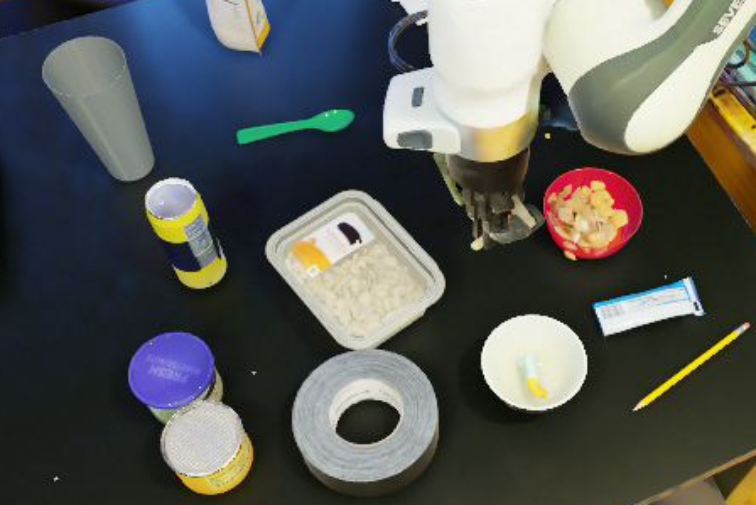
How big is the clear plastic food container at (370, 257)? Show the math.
Physical size ≈ 14.7 cm
Opposite edges: (308, 307), (402, 228)
Size in pixels = √((402 - 308)² + (307 - 228)²) = 123 px
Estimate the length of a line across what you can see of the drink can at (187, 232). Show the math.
Physical size ≈ 5.9 cm
Opposite edges: (162, 245), (210, 221)
Size in pixels = √((210 - 162)² + (245 - 221)²) = 54 px
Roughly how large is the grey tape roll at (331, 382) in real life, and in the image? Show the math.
Physical size ≈ 16.1 cm
Opposite edges: (365, 349), (365, 496)
Size in pixels = 496 - 349 = 147 px
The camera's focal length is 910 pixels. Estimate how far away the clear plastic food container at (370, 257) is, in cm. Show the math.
Depth = focal length · physical size / size in pixels = 910 · 14.7 / 123 = 108.8 cm
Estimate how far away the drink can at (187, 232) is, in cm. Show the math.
Depth = focal length · physical size / size in pixels = 910 · 5.9 / 54 = 99.4 cm
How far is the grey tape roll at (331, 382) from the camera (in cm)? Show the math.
Depth = focal length · physical size / size in pixels = 910 · 16.1 / 147 = 99.7 cm
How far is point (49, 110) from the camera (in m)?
1.229
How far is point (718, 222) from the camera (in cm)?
116.1
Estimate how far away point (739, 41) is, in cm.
63.3
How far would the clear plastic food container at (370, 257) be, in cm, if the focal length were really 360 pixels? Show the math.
Depth = focal length · physical size / size in pixels = 360 · 14.7 / 123 = 43.0 cm
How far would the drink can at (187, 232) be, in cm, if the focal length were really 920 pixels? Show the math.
Depth = focal length · physical size / size in pixels = 920 · 5.9 / 54 = 100.5 cm
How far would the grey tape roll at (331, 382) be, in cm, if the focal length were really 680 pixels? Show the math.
Depth = focal length · physical size / size in pixels = 680 · 16.1 / 147 = 74.5 cm
